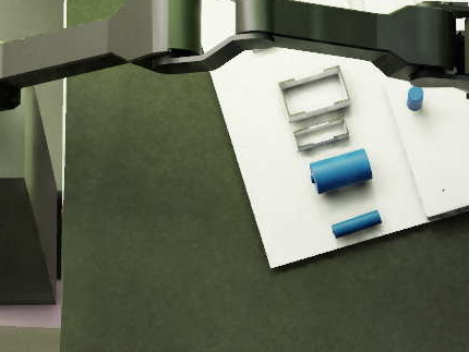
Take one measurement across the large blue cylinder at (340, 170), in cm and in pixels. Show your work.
Physical size ~ 6.2 cm
Opposite edges: (310, 179), (369, 163)
Apparent size = sqrt((369 - 310)**2 + (179 - 163)**2) = 61 px
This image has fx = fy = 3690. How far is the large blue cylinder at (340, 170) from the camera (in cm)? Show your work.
Distance = focal length * physical size / apparent size = 3690 * 6.2 / 61 = 375.0 cm
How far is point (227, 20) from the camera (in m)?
3.806
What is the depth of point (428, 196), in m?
3.740
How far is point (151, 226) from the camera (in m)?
3.743
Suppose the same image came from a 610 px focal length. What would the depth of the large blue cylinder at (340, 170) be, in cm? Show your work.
Distance = focal length * physical size / apparent size = 610 * 6.2 / 61 = 62.0 cm
